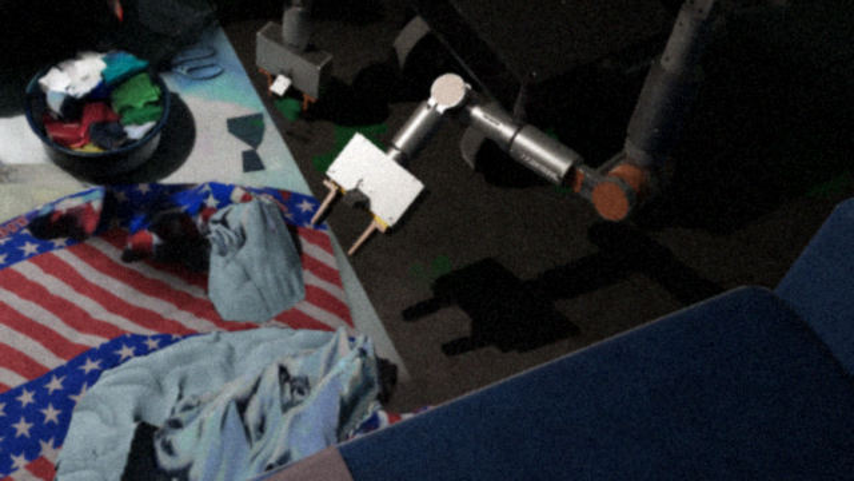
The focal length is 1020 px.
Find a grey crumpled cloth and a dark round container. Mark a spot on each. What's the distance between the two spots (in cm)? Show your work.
Grey crumpled cloth: pixel (255, 277), depth ≈ 176.4 cm
Dark round container: pixel (91, 159), depth ≈ 181.7 cm
Difference in the image plane ≈ 36.5 cm
Depth difference = 181.7 - 176.4 = 5.3 cm
Distance = sqrt(difference in the image plane^2 + depth difference^2) = sqrt(36.5^2 + 5.3^2) = 36.9 cm
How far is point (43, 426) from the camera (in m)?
1.579
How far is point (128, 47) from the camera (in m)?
2.076
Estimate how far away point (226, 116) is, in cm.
200.9
